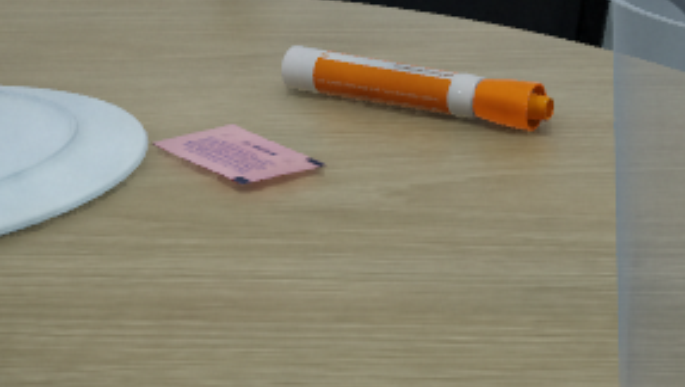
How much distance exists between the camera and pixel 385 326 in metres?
0.277

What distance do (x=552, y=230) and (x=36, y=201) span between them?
160 mm

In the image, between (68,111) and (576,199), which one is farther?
(68,111)

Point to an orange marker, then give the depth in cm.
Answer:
[371, 77], 45.1 cm

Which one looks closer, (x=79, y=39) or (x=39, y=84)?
(x=39, y=84)

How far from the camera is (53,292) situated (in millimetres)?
299

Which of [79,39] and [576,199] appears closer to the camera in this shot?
[576,199]

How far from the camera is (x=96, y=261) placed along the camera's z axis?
0.317 metres

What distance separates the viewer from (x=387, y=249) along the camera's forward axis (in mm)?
321

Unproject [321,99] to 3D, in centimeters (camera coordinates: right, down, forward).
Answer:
(-0.9, -4.0, 46.9)

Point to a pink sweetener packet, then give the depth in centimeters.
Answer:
[213,154], 39.5 centimeters

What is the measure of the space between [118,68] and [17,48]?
72mm

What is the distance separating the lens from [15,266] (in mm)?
315

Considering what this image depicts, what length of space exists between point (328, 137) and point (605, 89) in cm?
13.1

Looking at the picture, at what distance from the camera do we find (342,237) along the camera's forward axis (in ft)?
1.082

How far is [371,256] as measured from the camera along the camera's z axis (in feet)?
1.038

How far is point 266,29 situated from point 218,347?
34.9 centimetres

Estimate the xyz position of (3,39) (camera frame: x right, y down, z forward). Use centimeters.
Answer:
(-17.6, -8.0, 58.4)

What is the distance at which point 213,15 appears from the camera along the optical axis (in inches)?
24.83
